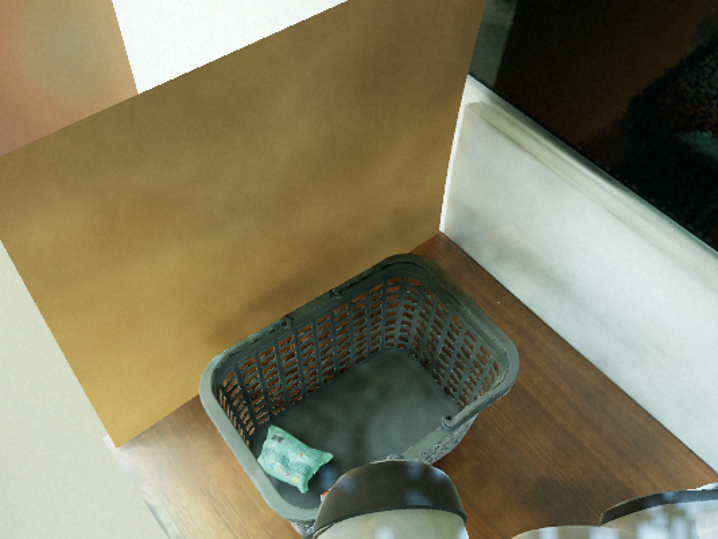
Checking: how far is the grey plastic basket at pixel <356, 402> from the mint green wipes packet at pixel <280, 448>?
about 6.6in
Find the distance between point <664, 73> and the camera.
about 38.4in
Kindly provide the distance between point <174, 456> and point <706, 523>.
about 35.8in
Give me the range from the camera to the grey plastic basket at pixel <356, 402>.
about 50.8in
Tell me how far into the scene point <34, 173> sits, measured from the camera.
about 29.6in
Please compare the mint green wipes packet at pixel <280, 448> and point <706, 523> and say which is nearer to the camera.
point <706, 523>
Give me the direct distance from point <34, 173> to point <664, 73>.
about 32.4in
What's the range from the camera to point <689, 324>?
about 44.3in
